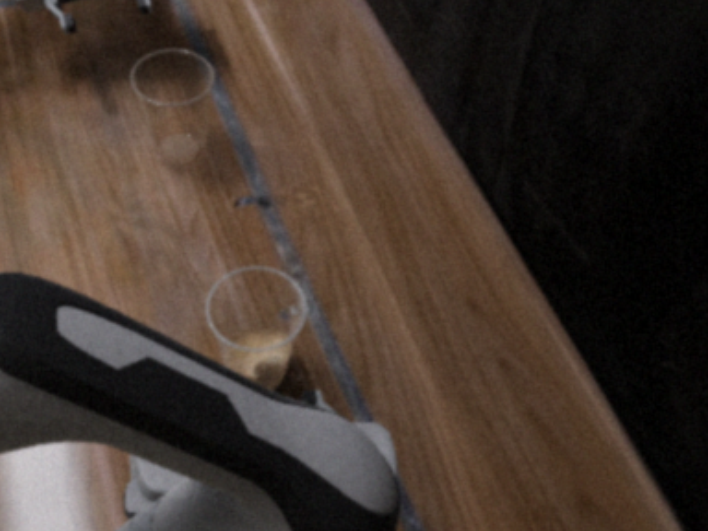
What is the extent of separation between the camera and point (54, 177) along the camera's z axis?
99.6cm

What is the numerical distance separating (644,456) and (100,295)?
0.619m

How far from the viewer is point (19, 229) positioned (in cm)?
94.7

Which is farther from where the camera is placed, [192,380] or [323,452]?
[323,452]

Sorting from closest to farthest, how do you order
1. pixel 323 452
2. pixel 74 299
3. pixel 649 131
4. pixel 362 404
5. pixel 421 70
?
pixel 74 299 → pixel 323 452 → pixel 649 131 → pixel 362 404 → pixel 421 70

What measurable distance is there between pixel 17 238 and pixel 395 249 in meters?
0.436

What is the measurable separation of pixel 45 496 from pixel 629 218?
2.042 ft

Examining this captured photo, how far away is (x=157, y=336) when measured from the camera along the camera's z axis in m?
0.390

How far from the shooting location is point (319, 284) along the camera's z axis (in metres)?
0.946

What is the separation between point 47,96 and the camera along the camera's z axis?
107.3 centimetres

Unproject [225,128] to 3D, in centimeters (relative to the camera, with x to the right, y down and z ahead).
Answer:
(-16.7, -17.8, 107.3)

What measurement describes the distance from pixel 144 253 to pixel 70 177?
14.8cm

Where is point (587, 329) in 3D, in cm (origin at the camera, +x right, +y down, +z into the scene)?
(26.2, 7.2, 93.4)

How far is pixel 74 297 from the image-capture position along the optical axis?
1.199ft

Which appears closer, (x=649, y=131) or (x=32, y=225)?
(x=649, y=131)

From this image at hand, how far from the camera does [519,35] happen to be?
2.927ft

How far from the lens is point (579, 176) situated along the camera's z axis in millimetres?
871
